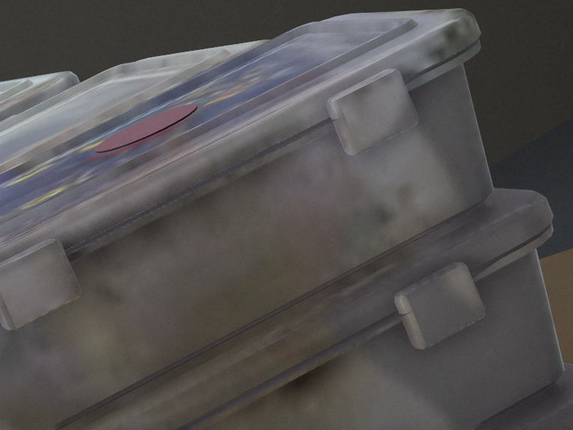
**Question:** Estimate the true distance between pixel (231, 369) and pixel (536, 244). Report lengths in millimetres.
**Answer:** 56 mm

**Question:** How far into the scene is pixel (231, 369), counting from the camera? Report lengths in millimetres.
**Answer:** 470 mm

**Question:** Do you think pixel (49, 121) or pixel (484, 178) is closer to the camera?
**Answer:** pixel (484, 178)

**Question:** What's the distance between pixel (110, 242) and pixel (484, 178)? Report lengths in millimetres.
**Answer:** 65 mm

